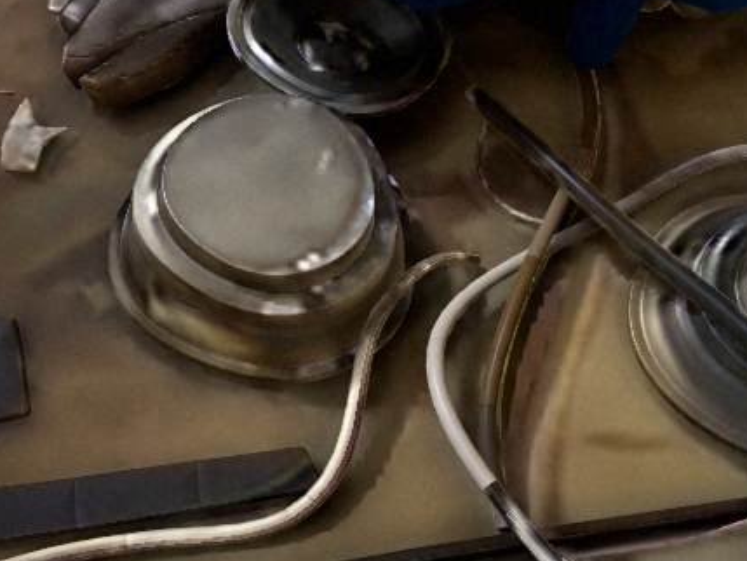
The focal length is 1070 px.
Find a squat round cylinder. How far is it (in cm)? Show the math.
Pixel: (248, 258)
Edges: (189, 360), (340, 111)
Size in the image = √((340 − 189)² + (360 − 111)²) = 291 px
True size ≈ 6.7 cm
Depth = focal length × true size / size in the image = 1070 × 6.7 / 291 = 24.6 cm
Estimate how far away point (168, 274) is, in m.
0.24
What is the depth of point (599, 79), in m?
0.29
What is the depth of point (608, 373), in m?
0.25
